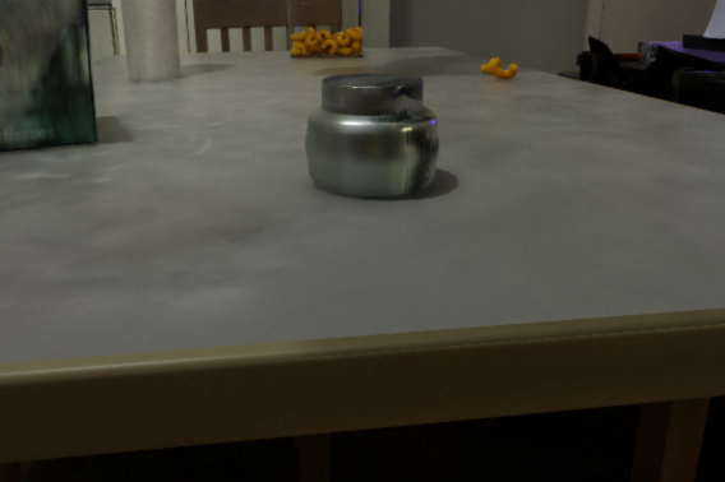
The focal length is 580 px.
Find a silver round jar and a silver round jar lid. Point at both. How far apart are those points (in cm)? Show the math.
Silver round jar: at (337, 152), depth ≈ 32.8 cm
Silver round jar lid: at (347, 92), depth ≈ 32.7 cm
Difference in the image plane ≈ 3.4 cm
Depth difference = 32.8 - 32.7 = 0.1 cm
Distance = √(difference in the image plane² + depth difference²) = √(3.4² + 0.1²) = 3.4 cm
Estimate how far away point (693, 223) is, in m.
0.287
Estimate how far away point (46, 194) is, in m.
0.348
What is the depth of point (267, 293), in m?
0.225
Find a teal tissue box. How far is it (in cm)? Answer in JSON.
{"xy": [8, 40], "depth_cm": 43.1}
